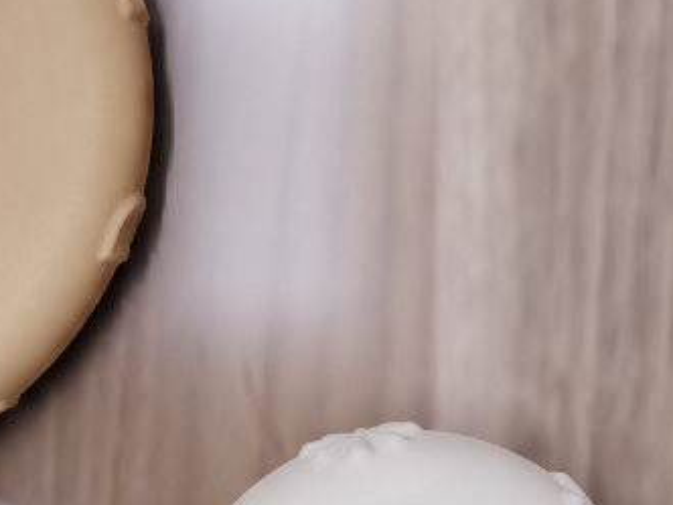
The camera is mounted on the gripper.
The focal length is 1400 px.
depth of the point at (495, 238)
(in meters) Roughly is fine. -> 0.18 m
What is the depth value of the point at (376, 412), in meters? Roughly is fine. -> 0.18 m
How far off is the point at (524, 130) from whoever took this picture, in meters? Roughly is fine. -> 0.18 m
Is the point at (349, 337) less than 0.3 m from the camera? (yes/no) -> yes
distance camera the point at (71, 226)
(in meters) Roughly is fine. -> 0.16 m
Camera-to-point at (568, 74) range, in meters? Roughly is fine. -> 0.18 m
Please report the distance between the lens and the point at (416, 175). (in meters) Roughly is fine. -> 0.18 m
